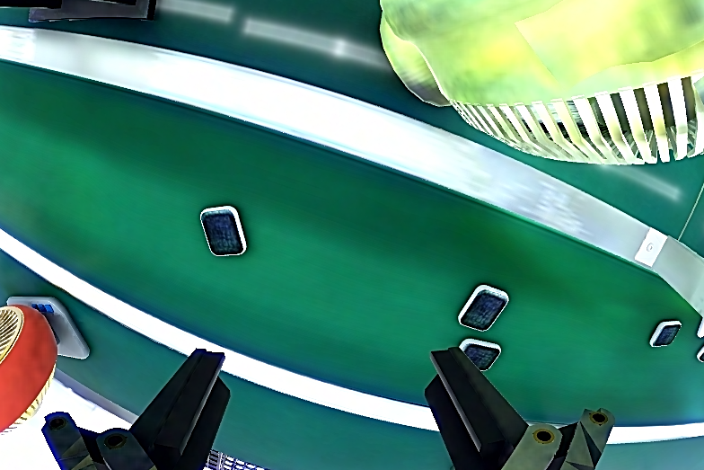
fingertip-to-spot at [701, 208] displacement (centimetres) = 42.1 right, 4.9 up, 10.3 forward
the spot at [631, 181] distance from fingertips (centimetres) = 32.1
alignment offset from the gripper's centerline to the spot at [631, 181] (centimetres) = 29.0 right, 7.3 up
